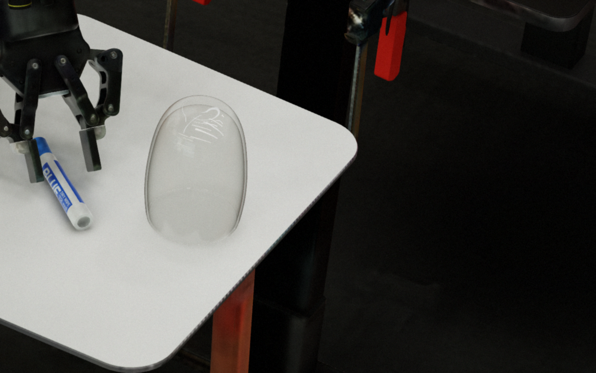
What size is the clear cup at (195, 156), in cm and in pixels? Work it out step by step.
Actual size ≈ 13.0 cm
Endpoints: (195, 95), (195, 245)
Size in pixels = 245 - 95 = 150 px
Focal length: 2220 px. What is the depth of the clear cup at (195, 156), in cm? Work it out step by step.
Distance = focal length × actual size / size in pixels = 2220 × 13.0 / 150 = 192.4 cm
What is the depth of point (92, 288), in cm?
185.3
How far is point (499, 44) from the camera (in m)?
3.18
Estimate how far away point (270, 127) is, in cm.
205.6
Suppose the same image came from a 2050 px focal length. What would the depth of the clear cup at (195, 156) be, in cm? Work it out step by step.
Distance = focal length × actual size / size in pixels = 2050 × 13.0 / 150 = 177.7 cm
